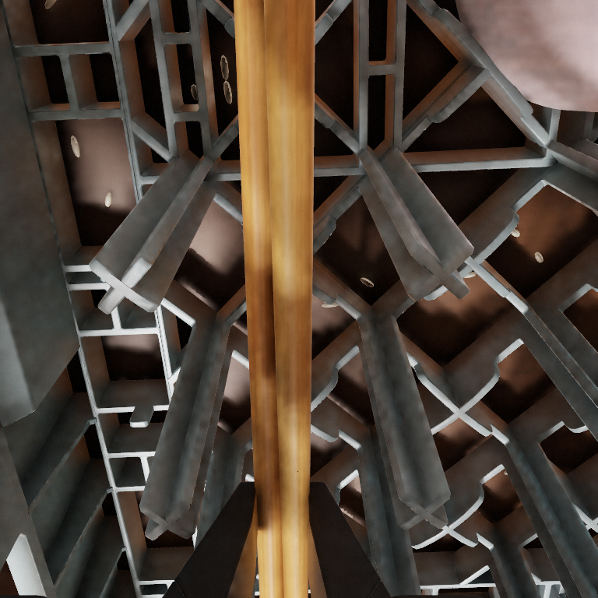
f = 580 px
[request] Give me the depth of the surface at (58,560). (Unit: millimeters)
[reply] 187
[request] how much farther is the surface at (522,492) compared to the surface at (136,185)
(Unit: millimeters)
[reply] 30
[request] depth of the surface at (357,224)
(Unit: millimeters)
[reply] 191
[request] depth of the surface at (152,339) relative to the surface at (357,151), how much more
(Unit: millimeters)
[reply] 46
